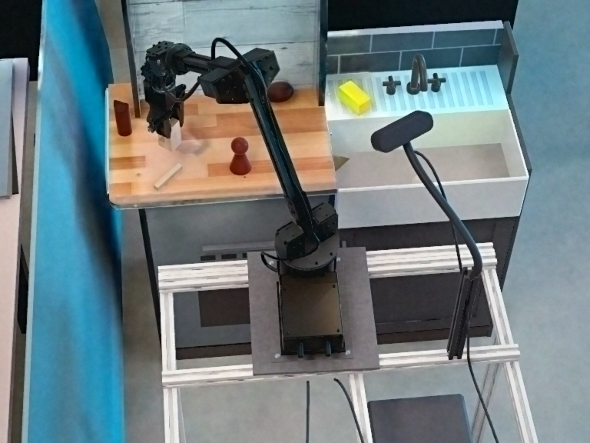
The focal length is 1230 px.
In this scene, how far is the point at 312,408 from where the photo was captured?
2483 mm

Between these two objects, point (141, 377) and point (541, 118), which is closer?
point (141, 377)

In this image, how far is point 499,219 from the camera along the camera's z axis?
7.461 ft

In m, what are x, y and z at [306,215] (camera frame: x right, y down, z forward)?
(0.016, -0.008, 1.805)

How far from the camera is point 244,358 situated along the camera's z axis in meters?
2.555

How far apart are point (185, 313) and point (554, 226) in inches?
35.32

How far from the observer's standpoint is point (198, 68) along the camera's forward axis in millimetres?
1851

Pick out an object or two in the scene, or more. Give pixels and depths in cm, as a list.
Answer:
- dark red cylinder (124,125): 218.7 cm
- wooden stick (167,178): 213.7 cm
- dark red toy (240,147): 210.9 cm
- wooden block (175,135): 210.5 cm
- yellow rectangular block (360,98): 223.7 cm

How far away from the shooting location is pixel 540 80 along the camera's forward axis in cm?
307.3

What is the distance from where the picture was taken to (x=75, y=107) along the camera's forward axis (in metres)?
2.280

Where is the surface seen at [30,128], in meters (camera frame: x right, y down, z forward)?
(-0.635, -0.222, 2.950)

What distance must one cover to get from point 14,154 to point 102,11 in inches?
52.44

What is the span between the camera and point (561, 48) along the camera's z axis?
10.317ft

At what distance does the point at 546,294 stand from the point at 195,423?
80.9 centimetres

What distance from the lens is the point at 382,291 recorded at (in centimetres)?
242.5

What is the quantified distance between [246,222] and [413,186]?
1.008 ft

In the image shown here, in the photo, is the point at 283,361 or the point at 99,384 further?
the point at 99,384

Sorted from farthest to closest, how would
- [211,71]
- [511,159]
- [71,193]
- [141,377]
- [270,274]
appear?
1. [141,377]
2. [511,159]
3. [71,193]
4. [270,274]
5. [211,71]
